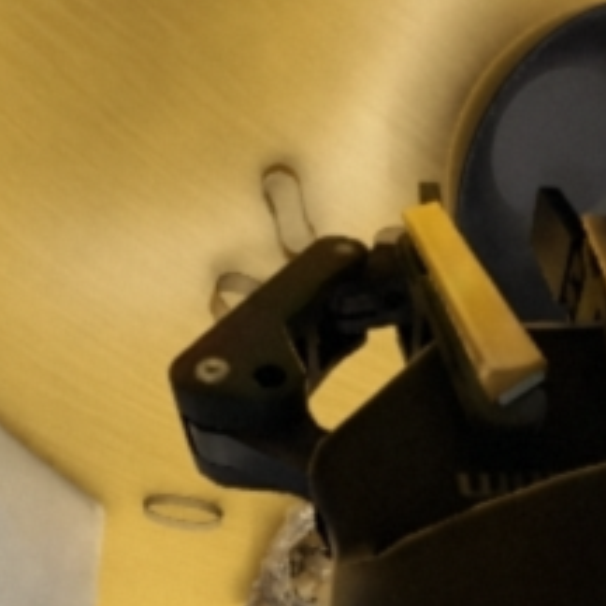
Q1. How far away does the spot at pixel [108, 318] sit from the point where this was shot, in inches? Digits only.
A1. 11.6

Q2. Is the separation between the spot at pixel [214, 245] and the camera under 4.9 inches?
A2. Nope.

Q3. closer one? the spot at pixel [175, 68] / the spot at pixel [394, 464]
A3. spot at pixel [394, 464]

